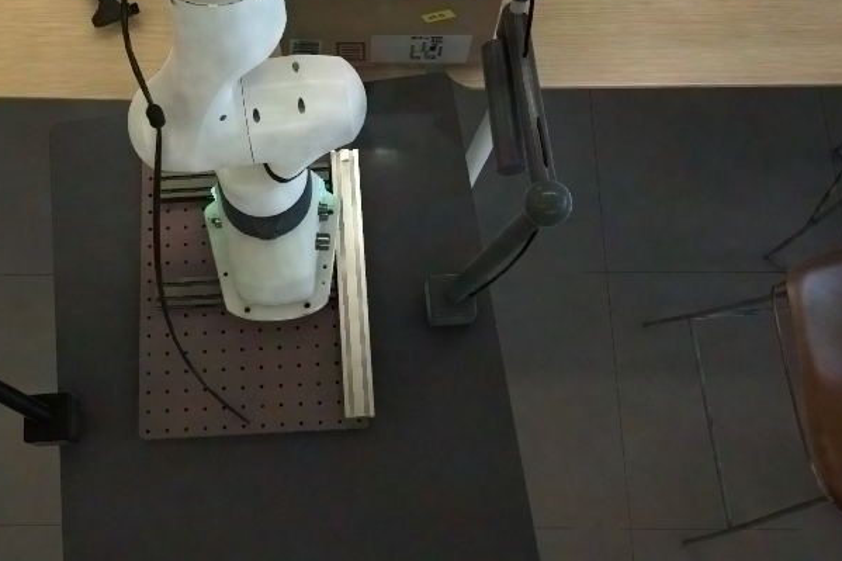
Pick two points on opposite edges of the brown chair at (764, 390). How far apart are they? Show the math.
True span ≈ 40.6 cm
Edges: (752, 298), (781, 518)
Apparent span = sqrt((781 - 752)^2 + (518 - 298)^2) = 222 px
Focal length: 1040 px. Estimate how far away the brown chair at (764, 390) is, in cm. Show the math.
Distance = focal length * true span / apparent span = 1040 * 40.6 / 222 = 190.2 cm
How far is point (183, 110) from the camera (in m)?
1.046
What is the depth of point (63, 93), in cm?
170.7
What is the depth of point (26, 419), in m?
1.317
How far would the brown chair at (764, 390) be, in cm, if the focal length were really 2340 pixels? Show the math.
Distance = focal length * true span / apparent span = 2340 * 40.6 / 222 = 427.9 cm
